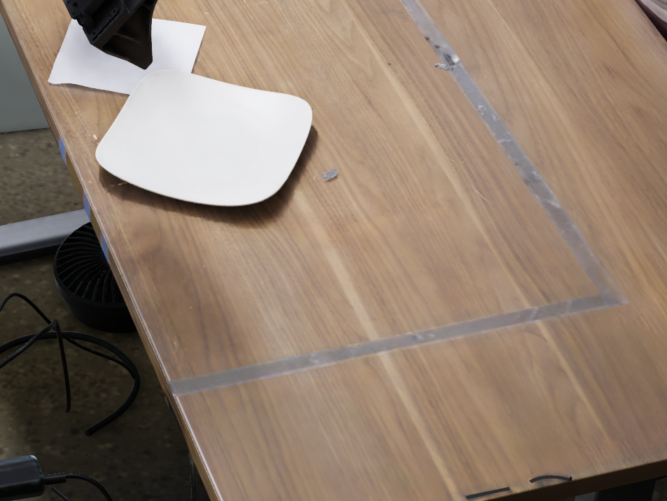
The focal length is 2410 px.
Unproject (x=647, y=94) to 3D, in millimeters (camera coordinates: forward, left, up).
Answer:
(2794, -363, 181)

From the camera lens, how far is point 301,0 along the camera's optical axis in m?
2.887

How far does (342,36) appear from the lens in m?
2.837

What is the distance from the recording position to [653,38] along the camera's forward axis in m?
2.880

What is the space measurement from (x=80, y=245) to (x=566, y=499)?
861mm

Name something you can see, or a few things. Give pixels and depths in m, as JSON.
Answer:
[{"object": "white rounded rectangular panel", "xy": [260, 149], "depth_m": 2.657}]

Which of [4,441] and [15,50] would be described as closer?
[4,441]

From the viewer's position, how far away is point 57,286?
3693 millimetres

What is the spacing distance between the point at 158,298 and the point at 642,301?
50.3cm

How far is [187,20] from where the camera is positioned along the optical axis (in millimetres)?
2838

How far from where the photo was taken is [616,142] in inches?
107.09

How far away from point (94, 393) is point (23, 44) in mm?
928

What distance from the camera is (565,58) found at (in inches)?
111.64

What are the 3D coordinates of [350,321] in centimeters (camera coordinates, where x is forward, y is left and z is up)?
(246.2, -1.8, -7.2)

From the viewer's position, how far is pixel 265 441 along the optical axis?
7.620 feet

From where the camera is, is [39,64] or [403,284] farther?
[39,64]

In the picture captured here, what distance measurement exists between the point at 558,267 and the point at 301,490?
1.429 feet

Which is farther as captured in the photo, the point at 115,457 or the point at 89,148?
the point at 115,457
